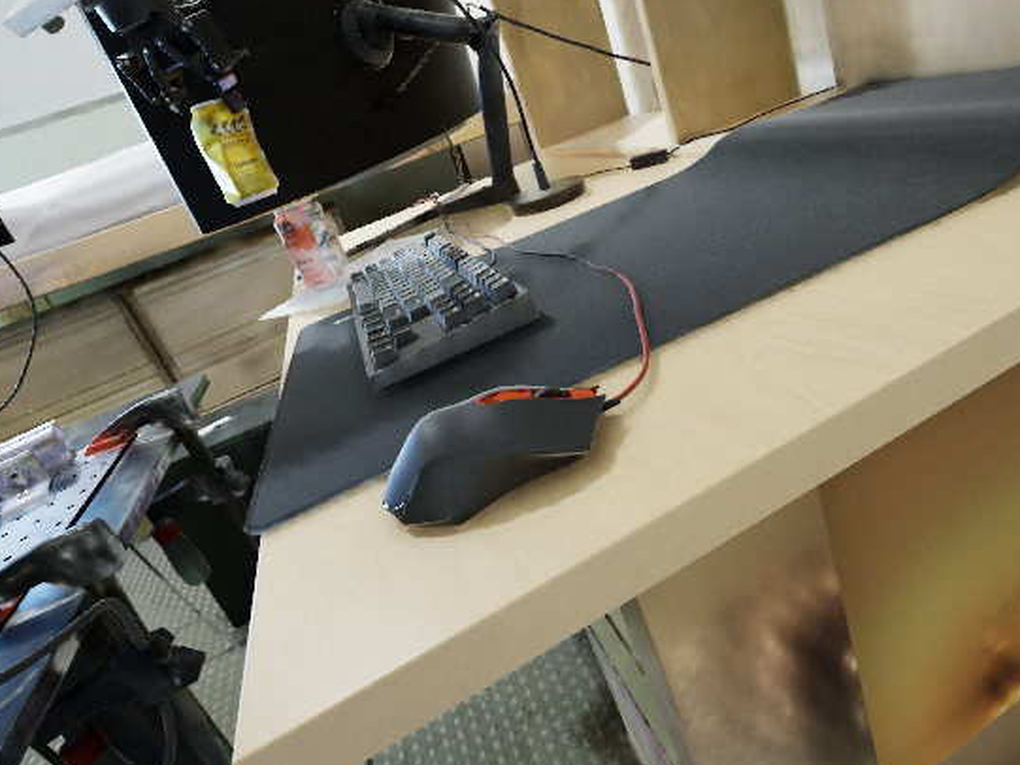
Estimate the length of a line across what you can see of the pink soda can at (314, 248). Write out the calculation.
True span ≈ 11.8 cm
Endpoints: (293, 205), (334, 286)
Apparent span = sqrt((334 - 293)^2 + (286 - 205)^2) = 91 px
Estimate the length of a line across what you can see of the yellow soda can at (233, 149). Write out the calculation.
True span ≈ 6.4 cm
Endpoints: (206, 161), (256, 140)
Apparent span = sqrt((256 - 206)^2 + (161 - 140)^2) = 54 px
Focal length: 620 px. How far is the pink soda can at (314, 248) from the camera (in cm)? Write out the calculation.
Depth = focal length * true span / apparent span = 620 * 11.8 / 91 = 80.4 cm
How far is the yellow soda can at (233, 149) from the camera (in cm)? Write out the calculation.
Depth = focal length * true span / apparent span = 620 * 6.4 / 54 = 73.5 cm
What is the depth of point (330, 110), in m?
1.000
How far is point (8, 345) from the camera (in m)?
1.813
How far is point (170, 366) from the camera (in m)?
1.961
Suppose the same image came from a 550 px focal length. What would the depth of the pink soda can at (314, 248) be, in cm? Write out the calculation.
Depth = focal length * true span / apparent span = 550 * 11.8 / 91 = 71.3 cm
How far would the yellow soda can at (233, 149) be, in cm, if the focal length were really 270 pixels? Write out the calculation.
Depth = focal length * true span / apparent span = 270 * 6.4 / 54 = 32.0 cm
